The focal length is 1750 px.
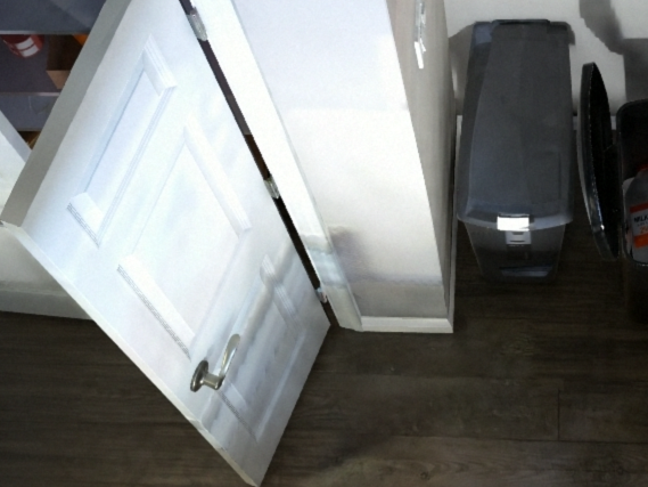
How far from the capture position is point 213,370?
357.0 centimetres

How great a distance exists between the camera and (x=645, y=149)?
13.620ft

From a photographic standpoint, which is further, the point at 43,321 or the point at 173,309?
the point at 43,321

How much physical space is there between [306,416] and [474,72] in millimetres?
1015

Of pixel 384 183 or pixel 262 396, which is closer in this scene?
pixel 384 183

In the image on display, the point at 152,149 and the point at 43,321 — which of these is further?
the point at 43,321

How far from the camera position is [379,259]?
3.915m

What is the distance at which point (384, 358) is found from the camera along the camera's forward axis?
14.493ft

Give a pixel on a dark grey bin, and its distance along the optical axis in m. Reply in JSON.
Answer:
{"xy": [521, 104], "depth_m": 3.893}

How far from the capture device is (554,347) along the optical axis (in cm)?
437.4

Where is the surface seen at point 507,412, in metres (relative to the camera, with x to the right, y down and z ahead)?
(0.454, 0.417, 4.338)

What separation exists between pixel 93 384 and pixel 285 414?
1.741 feet

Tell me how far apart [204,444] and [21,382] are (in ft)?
1.685

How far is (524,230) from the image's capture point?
3867 millimetres

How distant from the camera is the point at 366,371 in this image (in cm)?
441.3

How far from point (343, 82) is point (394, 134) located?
244 mm

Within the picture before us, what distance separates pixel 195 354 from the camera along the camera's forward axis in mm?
3409

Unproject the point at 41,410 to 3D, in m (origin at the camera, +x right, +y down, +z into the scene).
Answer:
(-0.723, 0.426, 4.486)

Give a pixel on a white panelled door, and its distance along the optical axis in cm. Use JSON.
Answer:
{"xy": [153, 189], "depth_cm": 285.9}
